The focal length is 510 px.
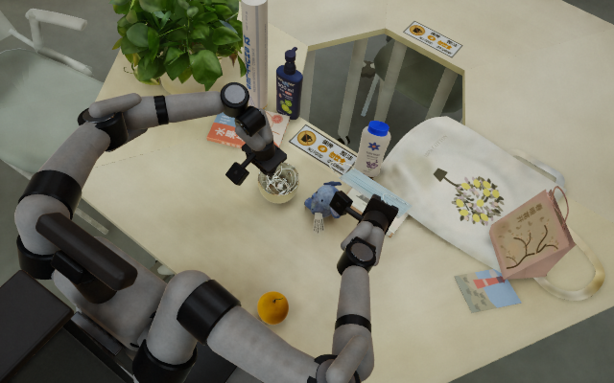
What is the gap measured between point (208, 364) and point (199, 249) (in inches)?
22.32

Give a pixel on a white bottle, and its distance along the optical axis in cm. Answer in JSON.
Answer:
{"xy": [371, 146], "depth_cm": 133.7}

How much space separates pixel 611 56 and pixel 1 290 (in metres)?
1.96

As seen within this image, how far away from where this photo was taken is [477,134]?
1.55 metres

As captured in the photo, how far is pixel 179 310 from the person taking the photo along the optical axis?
77.9 cm

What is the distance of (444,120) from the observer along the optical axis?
1550 millimetres

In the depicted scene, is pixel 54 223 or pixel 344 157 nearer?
pixel 54 223

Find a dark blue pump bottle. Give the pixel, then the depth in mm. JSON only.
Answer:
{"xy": [290, 76], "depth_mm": 1406}

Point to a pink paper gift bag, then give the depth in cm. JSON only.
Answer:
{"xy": [519, 248], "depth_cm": 125.7}

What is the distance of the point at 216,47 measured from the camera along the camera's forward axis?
1.39 metres

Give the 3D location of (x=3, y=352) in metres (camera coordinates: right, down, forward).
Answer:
(-0.408, 0.217, 0.680)

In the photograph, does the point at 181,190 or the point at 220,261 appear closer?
the point at 220,261

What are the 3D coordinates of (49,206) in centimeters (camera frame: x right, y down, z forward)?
(-42.3, 2.4, 83.0)

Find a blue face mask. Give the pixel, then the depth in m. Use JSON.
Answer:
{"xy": [389, 196], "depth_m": 1.244}

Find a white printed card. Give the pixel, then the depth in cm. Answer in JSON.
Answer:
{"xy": [326, 148], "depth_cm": 149.8}

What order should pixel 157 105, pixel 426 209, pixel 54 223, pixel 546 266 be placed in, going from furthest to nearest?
1. pixel 426 209
2. pixel 546 266
3. pixel 157 105
4. pixel 54 223

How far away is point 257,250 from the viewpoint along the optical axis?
1309 millimetres

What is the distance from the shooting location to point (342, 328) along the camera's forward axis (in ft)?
2.77

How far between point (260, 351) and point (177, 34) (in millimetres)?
881

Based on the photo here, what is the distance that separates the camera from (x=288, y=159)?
1.47 m

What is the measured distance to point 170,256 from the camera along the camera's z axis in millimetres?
1285

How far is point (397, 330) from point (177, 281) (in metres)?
0.63
